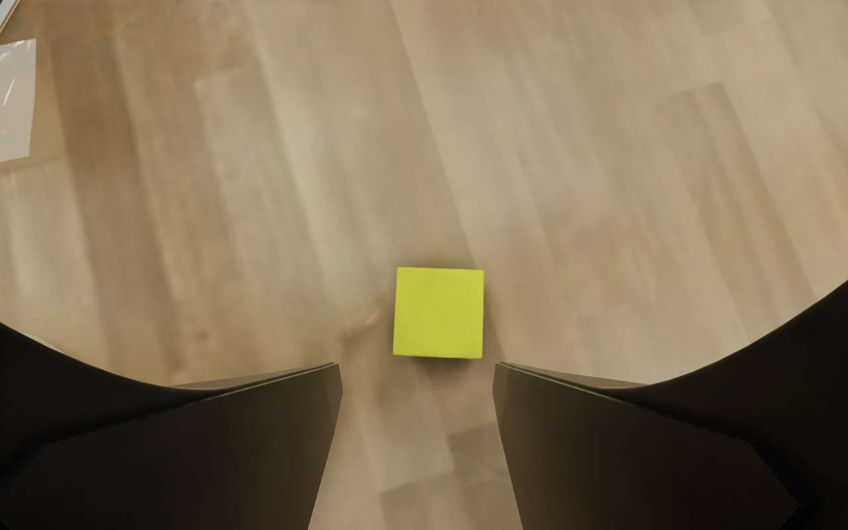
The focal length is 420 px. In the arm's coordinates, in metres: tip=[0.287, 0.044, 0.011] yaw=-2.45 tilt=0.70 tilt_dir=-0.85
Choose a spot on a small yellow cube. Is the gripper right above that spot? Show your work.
Small yellow cube: at (431, 329)
Going straight down, the gripper lands at: (420, 366)
Error right in the picture: about 0.004 m
Error up in the picture: about 0.013 m
Picture right, in the arm's axes = (cos(yaw), sin(yaw)) = (cos(-2.45), sin(-2.45)) = (-0.770, -0.638)
Picture up, in the arm's axes = (-sin(yaw), cos(yaw)) = (0.638, -0.770)
Move = error right * picture right + error up * picture up = 0.004 * (-0.770, -0.638) + 0.013 * (0.638, -0.770) = (0.005, -0.013) m
Goal = tip + move = (0.287, 0.044) + (0.005, -0.013) = (0.292, 0.031) m
Length of the move = sqrt(0.005^2 + (-0.013)^2) = 0.014 m
Lined up (within 0.02 m)? 0.014 < 0.02, so yes
